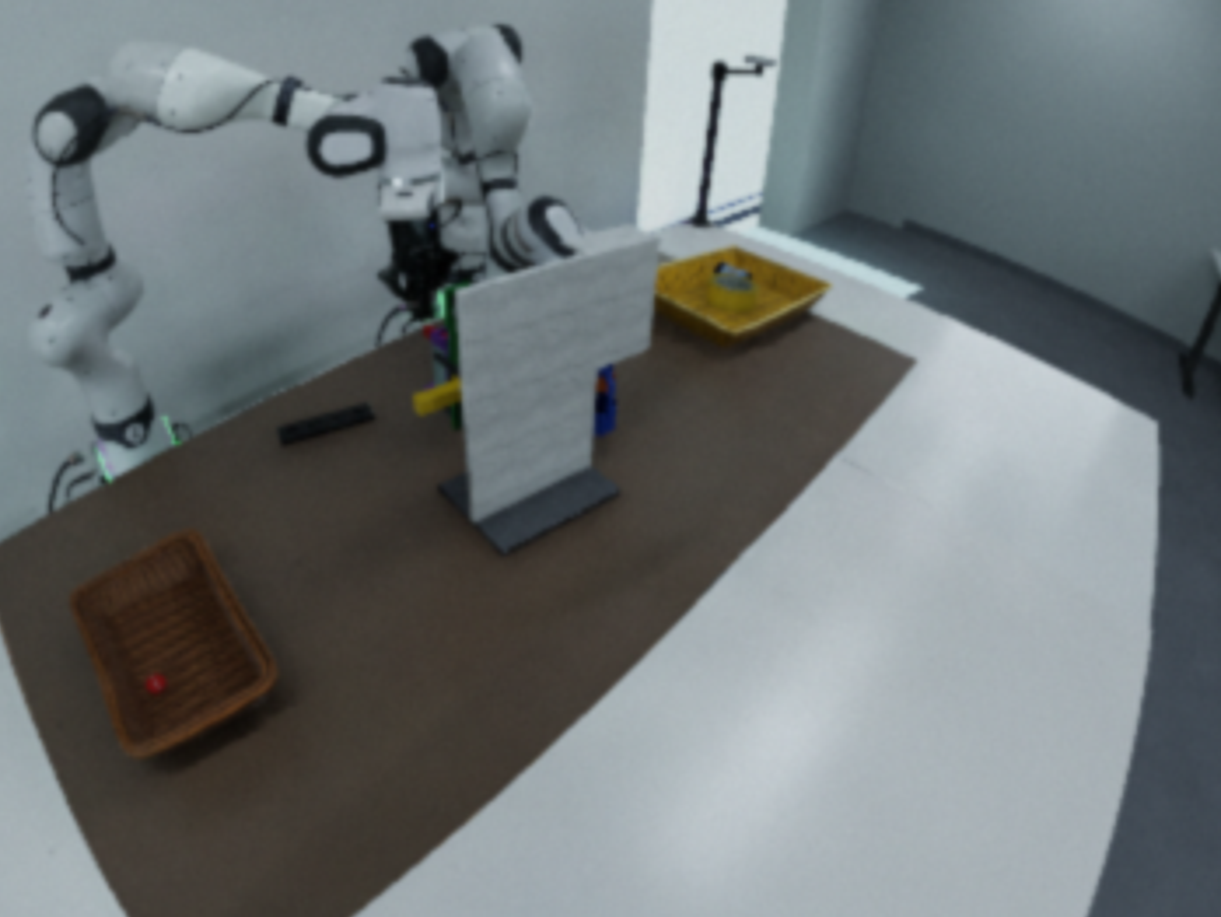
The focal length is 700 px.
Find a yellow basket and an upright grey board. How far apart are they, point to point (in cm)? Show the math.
Yellow basket: at (795, 292), depth ≈ 152.3 cm
Upright grey board: at (603, 316), depth ≈ 87.4 cm
Offset across the image ≈ 51.8 cm
Depth offset = 152.3 − 87.4 = 64.9 cm
Distance = √(offset across the image² + depth offset²) = √(51.8² + 64.9²) = 83.0 cm
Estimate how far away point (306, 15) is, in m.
1.391
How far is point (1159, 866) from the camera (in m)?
1.051
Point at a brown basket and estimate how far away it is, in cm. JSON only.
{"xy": [208, 628], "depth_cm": 75.3}
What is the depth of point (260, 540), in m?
0.891
